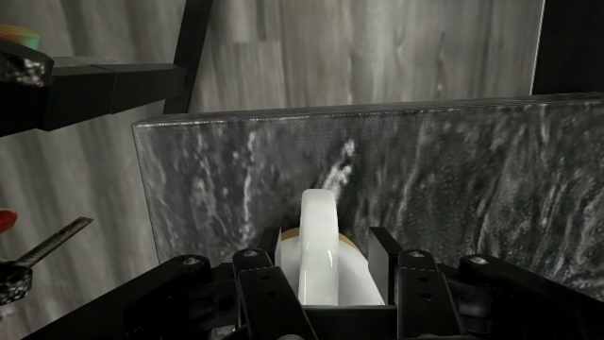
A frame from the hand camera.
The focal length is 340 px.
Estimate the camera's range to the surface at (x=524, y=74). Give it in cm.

Approx. 115.9 cm

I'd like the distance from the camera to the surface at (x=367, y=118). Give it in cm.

Approx. 22.2 cm

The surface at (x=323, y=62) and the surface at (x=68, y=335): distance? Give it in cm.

Approx. 114.8 cm

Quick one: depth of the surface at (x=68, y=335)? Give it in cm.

Approx. 7.0 cm

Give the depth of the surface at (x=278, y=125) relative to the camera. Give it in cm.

Approx. 22.3 cm

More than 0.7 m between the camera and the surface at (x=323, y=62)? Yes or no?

Yes

